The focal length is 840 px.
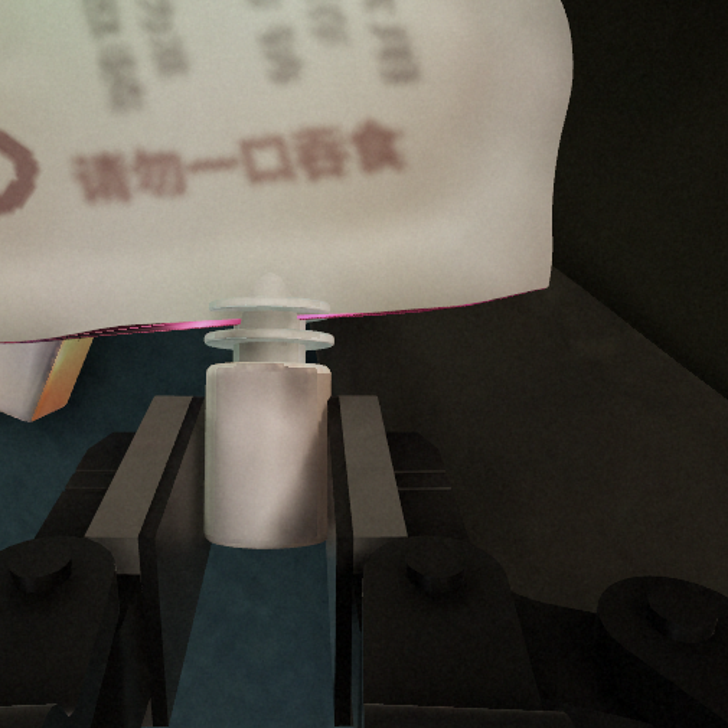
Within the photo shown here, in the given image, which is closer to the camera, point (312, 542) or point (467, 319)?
point (312, 542)

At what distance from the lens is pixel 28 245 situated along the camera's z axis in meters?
0.102

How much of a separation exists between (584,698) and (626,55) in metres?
0.200

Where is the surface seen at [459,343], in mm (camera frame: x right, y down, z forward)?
(24, -5, 218)

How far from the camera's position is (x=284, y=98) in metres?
0.102

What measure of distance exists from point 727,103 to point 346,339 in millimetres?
122

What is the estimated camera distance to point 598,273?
230mm

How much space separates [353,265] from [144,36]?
0.125 ft

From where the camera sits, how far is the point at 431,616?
0.066 meters

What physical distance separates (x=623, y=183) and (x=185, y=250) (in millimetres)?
158

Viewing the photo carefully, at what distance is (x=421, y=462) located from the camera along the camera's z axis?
0.331 feet

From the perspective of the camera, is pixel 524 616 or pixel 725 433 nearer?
pixel 524 616

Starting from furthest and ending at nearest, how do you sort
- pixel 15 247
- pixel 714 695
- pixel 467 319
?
pixel 467 319, pixel 15 247, pixel 714 695

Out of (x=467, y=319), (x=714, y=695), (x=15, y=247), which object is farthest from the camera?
(x=467, y=319)

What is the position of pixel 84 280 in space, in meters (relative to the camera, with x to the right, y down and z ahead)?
(-0.035, -0.011, 0.104)

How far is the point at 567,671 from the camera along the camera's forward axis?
68mm

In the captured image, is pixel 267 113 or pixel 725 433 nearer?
pixel 267 113

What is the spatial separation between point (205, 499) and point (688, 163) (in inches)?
7.00

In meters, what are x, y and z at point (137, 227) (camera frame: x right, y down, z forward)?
(-0.028, -0.017, 0.103)

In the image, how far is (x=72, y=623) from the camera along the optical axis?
0.063 m

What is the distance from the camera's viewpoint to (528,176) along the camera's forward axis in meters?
0.110

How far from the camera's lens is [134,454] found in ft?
0.301
